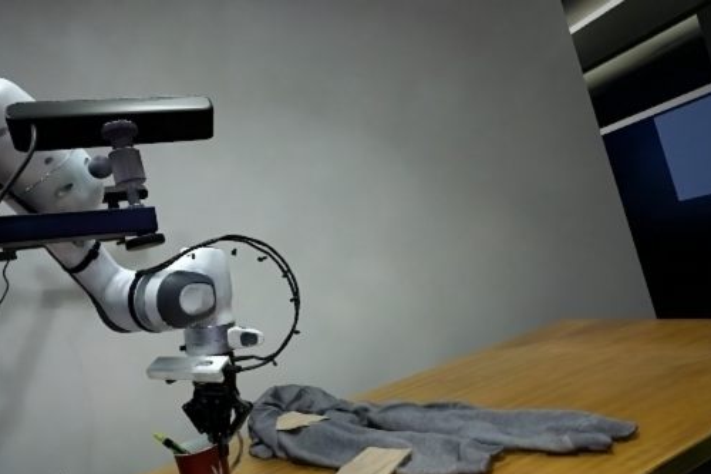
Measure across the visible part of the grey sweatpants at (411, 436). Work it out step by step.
Real span ≈ 64.5 cm
Endpoints: (247, 422), (578, 452)
Apparent span = √((578 - 247)² + (452 - 422)²) = 332 px
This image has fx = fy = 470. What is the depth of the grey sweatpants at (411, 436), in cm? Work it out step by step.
Distance = focal length · real span / apparent span = 470 · 64.5 / 332 = 91.3 cm
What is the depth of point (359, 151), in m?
1.602
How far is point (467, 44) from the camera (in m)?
1.862
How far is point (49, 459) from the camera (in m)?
1.144
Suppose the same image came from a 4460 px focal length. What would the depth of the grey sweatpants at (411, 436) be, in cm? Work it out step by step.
Distance = focal length · real span / apparent span = 4460 · 64.5 / 332 = 866.5 cm
